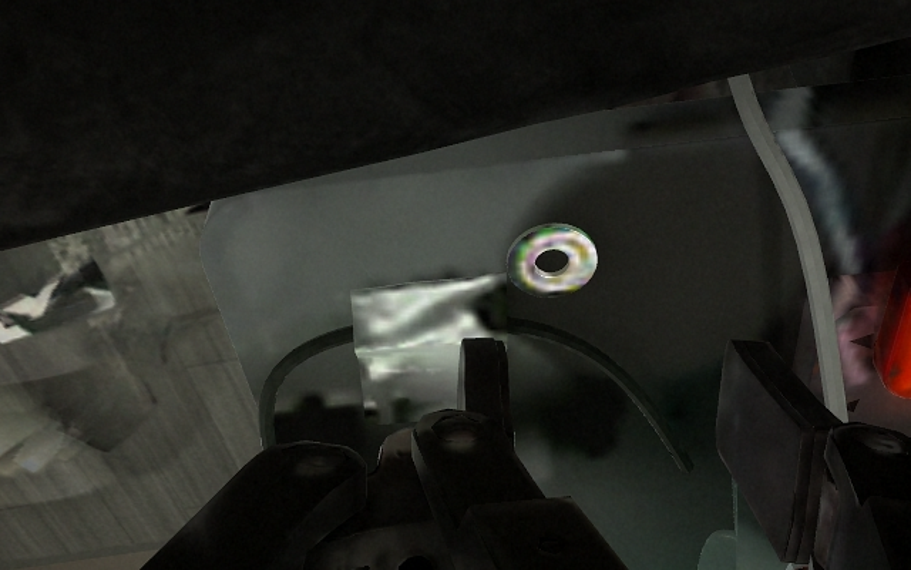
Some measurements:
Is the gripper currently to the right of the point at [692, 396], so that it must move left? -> no
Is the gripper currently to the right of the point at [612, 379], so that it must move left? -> no
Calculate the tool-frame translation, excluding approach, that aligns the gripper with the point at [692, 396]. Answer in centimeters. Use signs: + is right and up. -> [4.3, -4.1]
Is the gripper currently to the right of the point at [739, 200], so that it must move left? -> no
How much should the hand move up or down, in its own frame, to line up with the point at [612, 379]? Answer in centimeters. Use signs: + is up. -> -3.4
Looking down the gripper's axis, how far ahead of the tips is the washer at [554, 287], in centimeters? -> 7.2
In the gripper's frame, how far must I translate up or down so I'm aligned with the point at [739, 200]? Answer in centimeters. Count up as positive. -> 2.3
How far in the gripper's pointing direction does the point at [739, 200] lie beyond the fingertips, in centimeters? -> 6.5
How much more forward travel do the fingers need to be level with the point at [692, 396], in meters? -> 0.093
